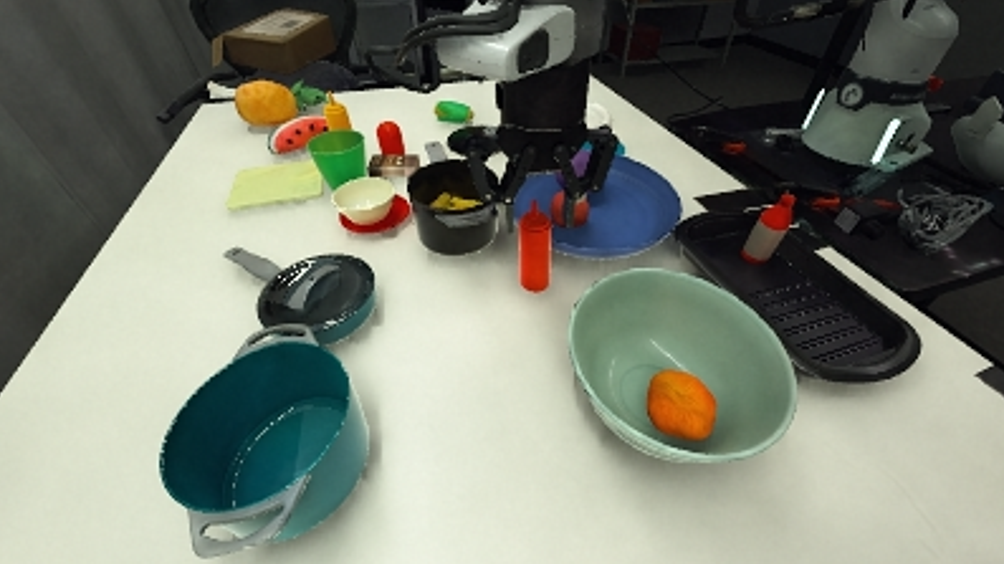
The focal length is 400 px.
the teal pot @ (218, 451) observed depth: 0.302 metres
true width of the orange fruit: 0.051 metres
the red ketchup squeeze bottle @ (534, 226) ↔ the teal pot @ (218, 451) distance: 0.316 metres
